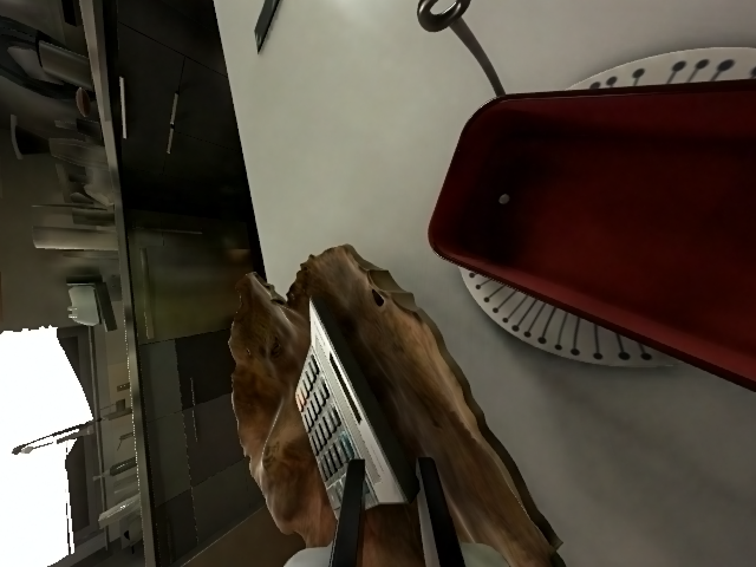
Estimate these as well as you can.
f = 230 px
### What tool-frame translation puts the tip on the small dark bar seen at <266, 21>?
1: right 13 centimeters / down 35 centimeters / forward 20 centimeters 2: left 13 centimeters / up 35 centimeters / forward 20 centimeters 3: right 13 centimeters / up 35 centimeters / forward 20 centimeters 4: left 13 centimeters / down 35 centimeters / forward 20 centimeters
2

